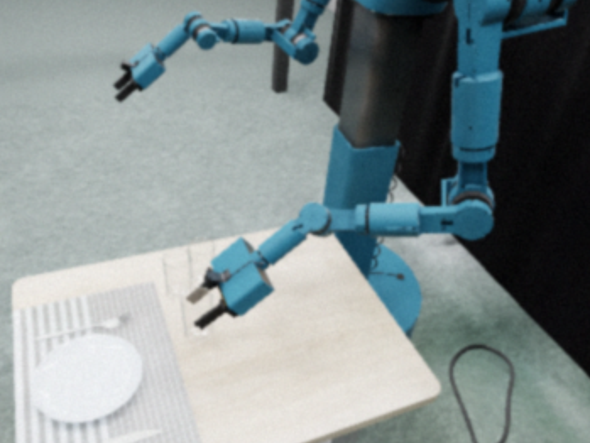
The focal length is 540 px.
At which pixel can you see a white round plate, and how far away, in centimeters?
(81, 382), 105.0 centimeters

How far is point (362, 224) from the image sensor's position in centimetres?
104.1

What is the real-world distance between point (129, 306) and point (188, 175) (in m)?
1.566

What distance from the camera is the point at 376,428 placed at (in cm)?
170.2

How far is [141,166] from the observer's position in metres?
2.746

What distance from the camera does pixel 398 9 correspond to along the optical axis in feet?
3.783

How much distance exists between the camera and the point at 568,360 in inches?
78.16

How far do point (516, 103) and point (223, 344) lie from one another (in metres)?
1.222

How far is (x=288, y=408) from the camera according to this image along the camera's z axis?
1056mm

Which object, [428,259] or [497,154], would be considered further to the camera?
[428,259]

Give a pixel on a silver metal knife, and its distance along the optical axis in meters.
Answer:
(117, 442), 0.967 meters

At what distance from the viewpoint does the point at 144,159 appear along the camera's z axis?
2797mm

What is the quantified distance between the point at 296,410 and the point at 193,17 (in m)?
1.086

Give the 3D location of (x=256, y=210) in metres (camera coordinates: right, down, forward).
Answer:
(-0.181, -0.050, 2.541)

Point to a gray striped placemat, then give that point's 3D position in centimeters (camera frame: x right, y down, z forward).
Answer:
(159,404), at (-25.9, 35.1, 103.6)

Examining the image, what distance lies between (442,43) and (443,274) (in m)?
0.932

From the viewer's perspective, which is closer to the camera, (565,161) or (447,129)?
(565,161)

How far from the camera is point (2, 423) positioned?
161.4 centimetres

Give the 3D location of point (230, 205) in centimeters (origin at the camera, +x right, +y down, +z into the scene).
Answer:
(-30.1, -7.4, 255.5)

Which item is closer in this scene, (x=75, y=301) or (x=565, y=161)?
(x=75, y=301)
